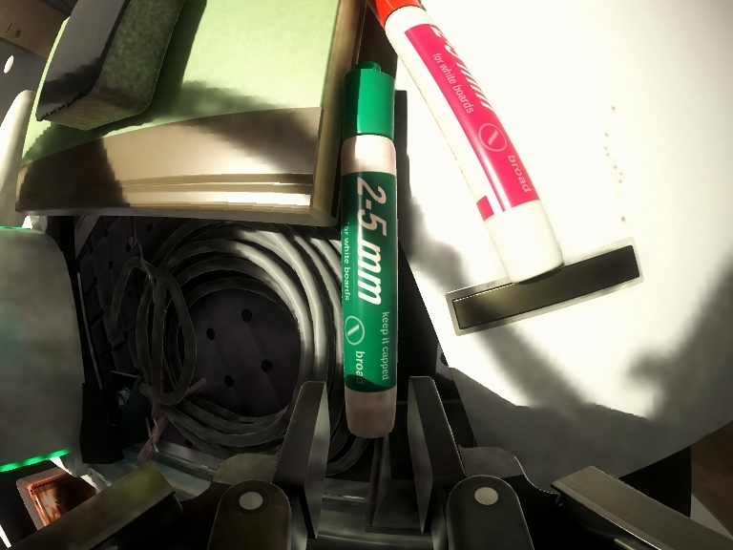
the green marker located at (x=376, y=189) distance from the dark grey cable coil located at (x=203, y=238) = 0.093 meters
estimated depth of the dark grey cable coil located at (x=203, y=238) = 0.139 meters
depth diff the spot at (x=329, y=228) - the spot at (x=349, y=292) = 0.037 meters
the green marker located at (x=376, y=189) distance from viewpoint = 0.091 meters
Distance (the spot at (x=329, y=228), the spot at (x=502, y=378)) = 0.086 meters
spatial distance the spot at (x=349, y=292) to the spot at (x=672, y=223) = 0.102 meters
